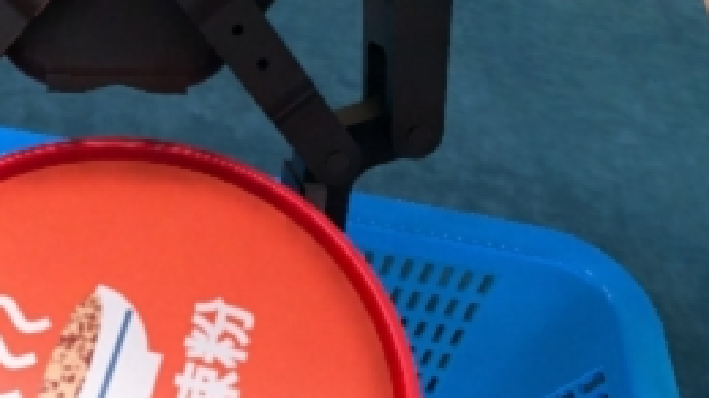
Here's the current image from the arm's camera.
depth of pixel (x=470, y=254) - 28cm
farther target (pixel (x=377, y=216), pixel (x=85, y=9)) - Pixel (x=377, y=216)
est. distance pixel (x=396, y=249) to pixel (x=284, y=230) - 13cm
